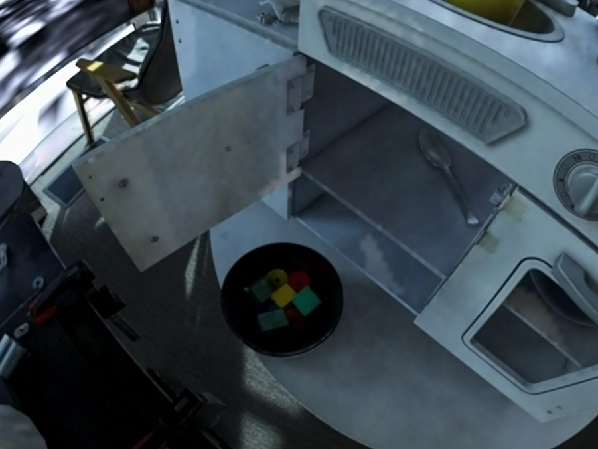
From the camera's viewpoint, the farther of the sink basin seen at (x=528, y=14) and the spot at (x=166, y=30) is the spot at (x=166, y=30).
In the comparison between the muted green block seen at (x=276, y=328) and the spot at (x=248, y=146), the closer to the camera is the spot at (x=248, y=146).
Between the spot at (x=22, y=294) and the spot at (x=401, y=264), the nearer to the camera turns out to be the spot at (x=22, y=294).
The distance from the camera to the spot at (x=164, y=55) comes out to 119.9 centimetres.
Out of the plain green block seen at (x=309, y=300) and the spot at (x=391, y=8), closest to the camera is the spot at (x=391, y=8).
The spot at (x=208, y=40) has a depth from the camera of 44.1 centimetres.
